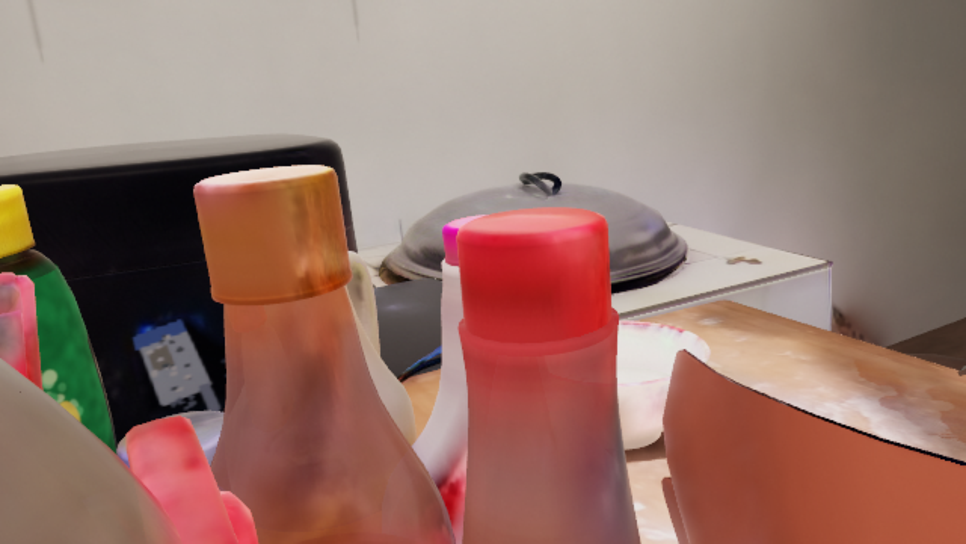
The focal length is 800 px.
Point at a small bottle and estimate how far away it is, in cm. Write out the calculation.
Pixel: (524, 442)
Edges: (468, 428), (620, 425)
Span in the image = √((620 - 468)² + (428 - 425)²) = 152 px
Real span ≈ 2.8 cm
Depth = focal length · real span / span in the image = 800 · 2.8 / 152 = 14.7 cm
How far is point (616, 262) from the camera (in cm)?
129.7
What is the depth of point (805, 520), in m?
0.097
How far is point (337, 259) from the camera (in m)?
0.182
